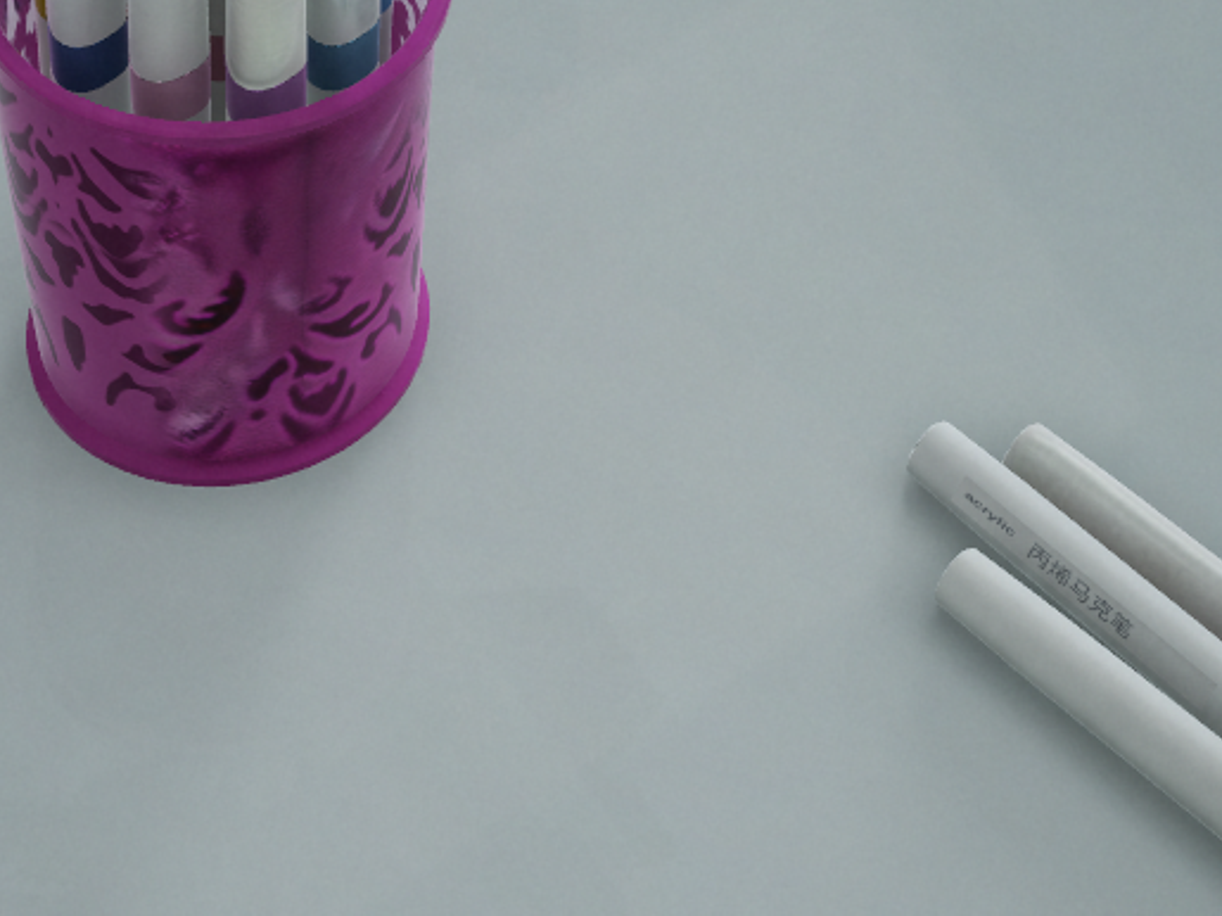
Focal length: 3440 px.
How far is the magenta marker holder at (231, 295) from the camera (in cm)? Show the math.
Real size ≈ 7.6 cm
Opposite edges: (7, 178), (426, 173)
Size in the image = √((426 − 7)² + (178 − 173)²) = 419 px
Depth = focal length × real size ÷ size in the image = 3440 × 7.6 ÷ 419 = 62.4 cm
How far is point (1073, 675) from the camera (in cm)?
60.7
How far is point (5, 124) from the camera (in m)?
0.610
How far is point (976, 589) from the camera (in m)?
0.619
